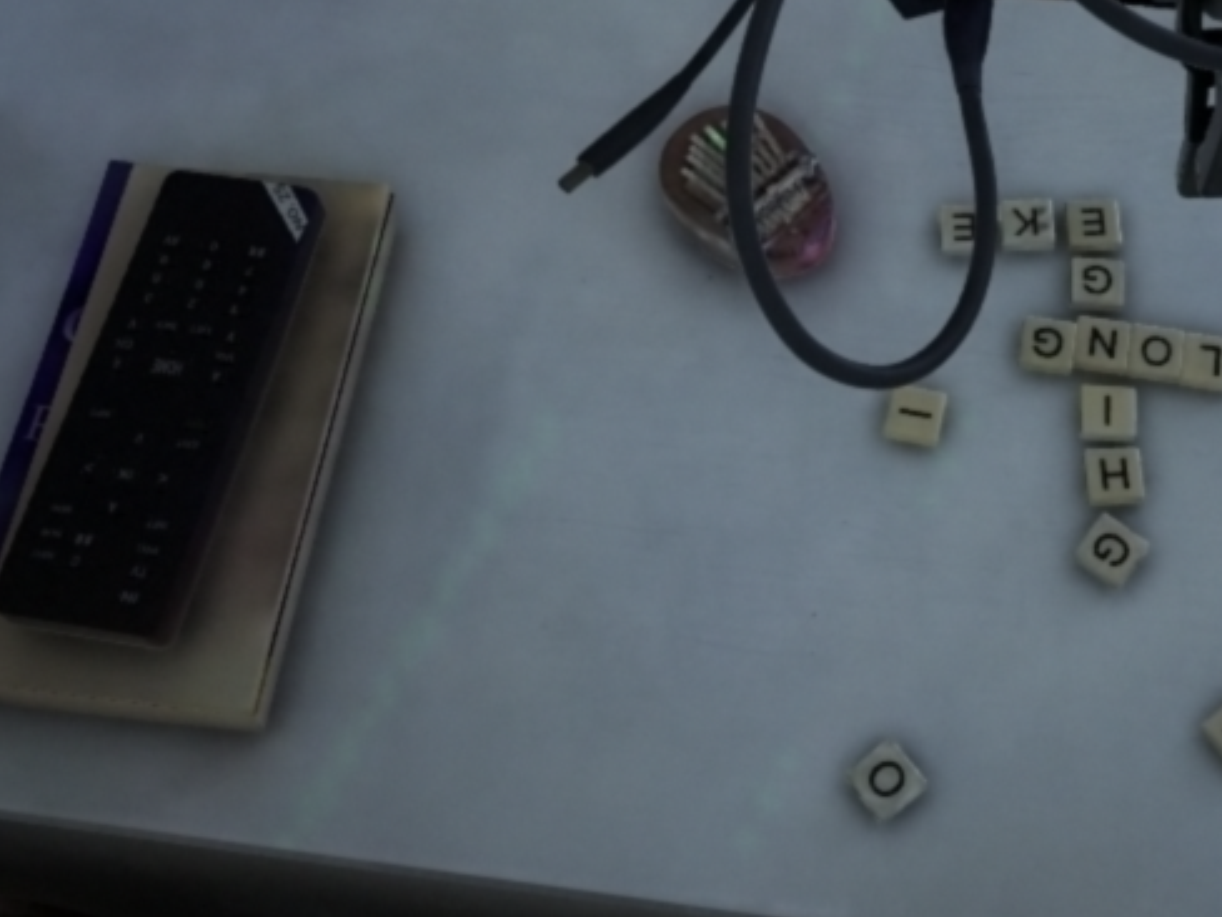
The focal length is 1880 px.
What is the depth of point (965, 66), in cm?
40.6
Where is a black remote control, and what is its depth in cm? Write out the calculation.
Position in the image: (194, 314)
Edge pixels: (76, 635), (244, 178)
Apparent span = √((244 − 76)² + (635 − 178)²) = 487 px
Real span ≈ 16.2 cm
Depth = focal length × real span ÷ apparent span = 1880 × 16.2 ÷ 487 = 62.5 cm
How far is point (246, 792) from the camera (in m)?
0.601
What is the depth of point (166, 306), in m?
0.625
